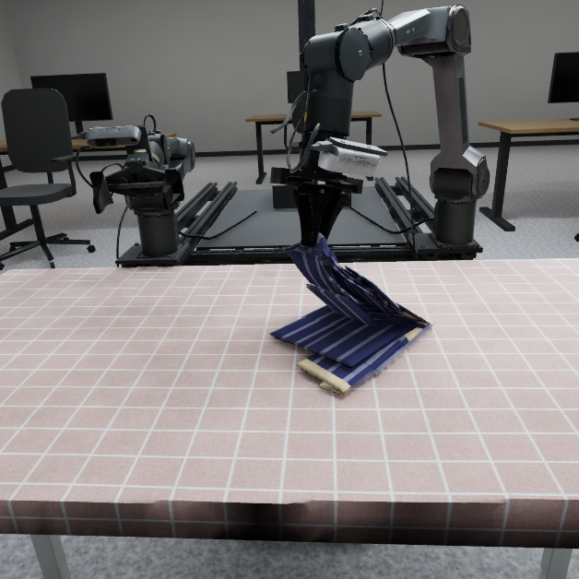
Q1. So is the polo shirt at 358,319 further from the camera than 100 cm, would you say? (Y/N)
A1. N

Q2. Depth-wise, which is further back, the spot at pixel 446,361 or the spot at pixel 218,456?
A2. the spot at pixel 446,361

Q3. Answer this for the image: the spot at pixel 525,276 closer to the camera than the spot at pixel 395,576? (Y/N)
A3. Y

